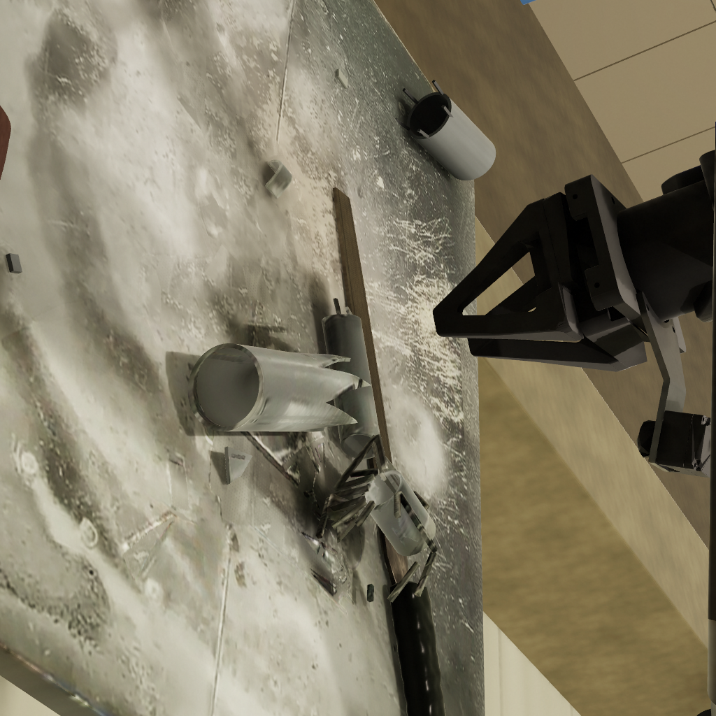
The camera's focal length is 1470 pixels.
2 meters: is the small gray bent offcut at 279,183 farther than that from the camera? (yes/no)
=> No
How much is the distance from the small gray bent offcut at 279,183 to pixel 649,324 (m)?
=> 0.218 meters
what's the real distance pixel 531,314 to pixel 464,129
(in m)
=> 0.344 meters
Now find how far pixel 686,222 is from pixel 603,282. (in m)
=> 0.050 meters
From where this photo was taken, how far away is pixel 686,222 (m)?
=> 0.667 meters
